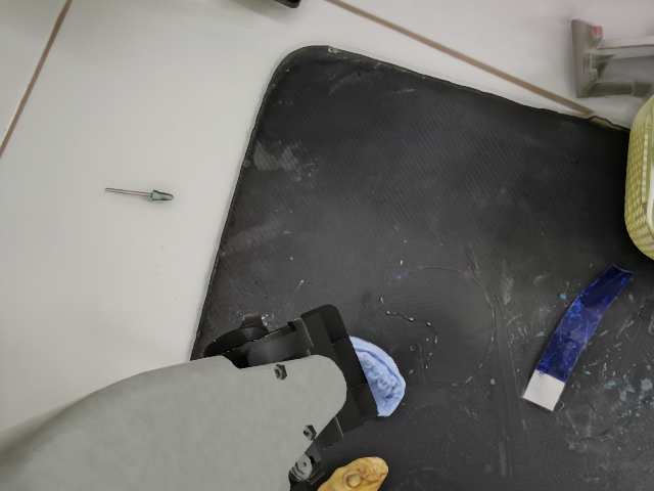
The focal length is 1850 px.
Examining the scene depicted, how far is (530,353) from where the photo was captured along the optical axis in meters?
1.160

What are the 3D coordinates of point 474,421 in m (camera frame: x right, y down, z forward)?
(0.092, 0.110, 1.154)

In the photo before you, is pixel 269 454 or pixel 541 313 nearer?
pixel 269 454

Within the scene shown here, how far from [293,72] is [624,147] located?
21.5cm

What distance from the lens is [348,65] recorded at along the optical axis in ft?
3.814

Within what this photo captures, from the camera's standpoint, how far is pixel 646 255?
1.156 meters

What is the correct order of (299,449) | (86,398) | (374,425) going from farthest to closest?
1. (374,425)
2. (299,449)
3. (86,398)

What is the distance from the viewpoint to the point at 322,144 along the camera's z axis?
115.8 centimetres

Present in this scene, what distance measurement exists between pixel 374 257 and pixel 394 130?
0.265 ft

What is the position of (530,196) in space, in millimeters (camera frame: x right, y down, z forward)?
(129, -31, 1166)

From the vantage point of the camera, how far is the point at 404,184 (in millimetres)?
1160

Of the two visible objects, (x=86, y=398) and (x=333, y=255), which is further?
(x=333, y=255)

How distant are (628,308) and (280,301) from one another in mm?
220

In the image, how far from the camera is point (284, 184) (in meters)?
1.155

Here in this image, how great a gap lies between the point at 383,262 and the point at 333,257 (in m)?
0.032

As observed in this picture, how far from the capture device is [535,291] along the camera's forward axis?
116.3 cm

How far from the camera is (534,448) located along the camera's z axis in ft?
3.794
